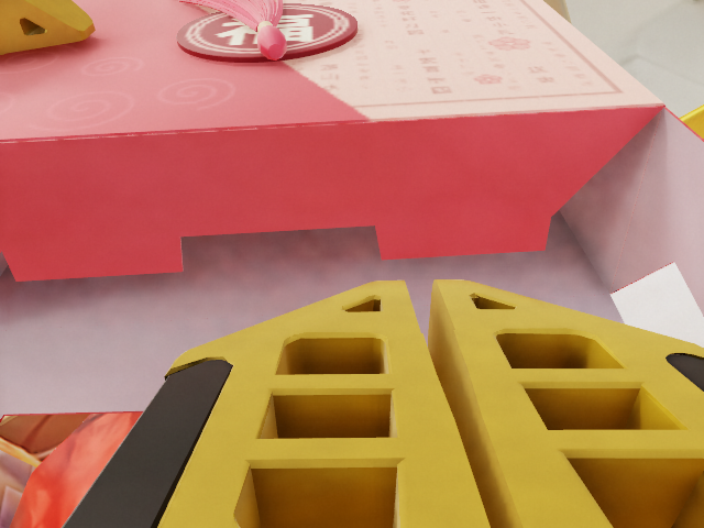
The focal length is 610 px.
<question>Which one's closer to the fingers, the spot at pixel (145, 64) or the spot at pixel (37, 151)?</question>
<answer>spot at pixel (37, 151)</answer>
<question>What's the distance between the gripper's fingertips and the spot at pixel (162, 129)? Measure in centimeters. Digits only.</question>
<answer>7.4</answer>
